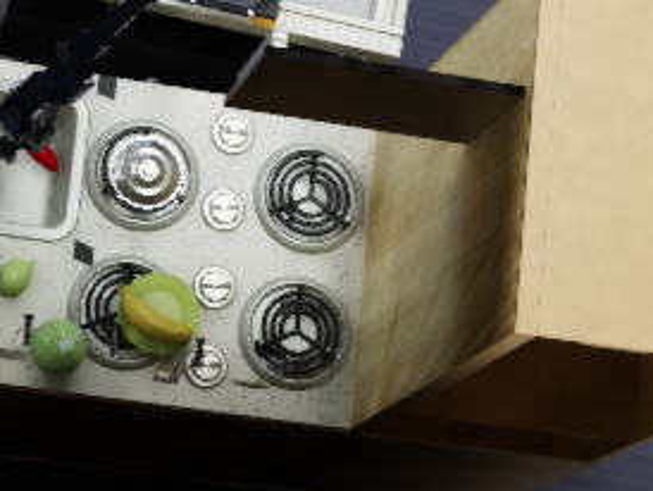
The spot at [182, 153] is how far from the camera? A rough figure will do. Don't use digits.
Three hundred thirty-one centimetres.
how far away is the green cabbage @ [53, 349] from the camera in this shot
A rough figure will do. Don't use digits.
Three hundred eighteen centimetres.
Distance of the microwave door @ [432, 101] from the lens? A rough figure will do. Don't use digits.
Two hundred seventy-eight centimetres.
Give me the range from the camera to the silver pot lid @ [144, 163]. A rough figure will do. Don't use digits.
Three hundred twenty-six centimetres.
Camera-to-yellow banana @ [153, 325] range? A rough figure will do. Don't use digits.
Three hundred twenty-one centimetres.
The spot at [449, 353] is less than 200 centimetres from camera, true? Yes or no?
No.
